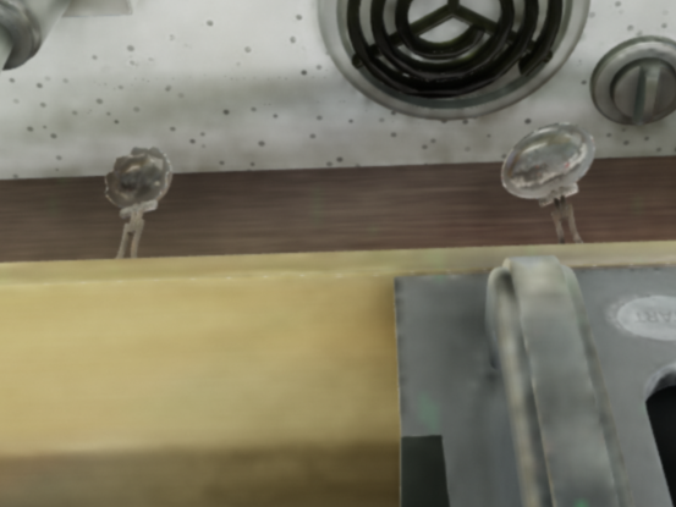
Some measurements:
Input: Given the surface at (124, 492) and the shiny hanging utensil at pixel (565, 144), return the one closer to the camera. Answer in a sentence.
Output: The surface at (124, 492) is nearer the lens.
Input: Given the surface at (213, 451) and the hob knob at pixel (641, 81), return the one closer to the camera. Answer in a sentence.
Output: The surface at (213, 451) is nearer the lens.
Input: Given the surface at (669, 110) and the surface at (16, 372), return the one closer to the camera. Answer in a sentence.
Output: The surface at (16, 372) is nearer the lens.
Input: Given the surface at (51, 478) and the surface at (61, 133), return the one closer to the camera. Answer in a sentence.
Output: The surface at (51, 478) is nearer the lens.
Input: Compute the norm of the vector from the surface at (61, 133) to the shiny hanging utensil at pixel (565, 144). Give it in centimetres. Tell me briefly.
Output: Roughly 27.3 centimeters in a straight line.
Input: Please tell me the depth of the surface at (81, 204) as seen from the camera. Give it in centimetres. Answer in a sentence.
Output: The depth is 54.5 centimeters.
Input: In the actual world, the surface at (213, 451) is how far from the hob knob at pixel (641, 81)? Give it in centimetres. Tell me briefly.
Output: ~30.4 centimeters
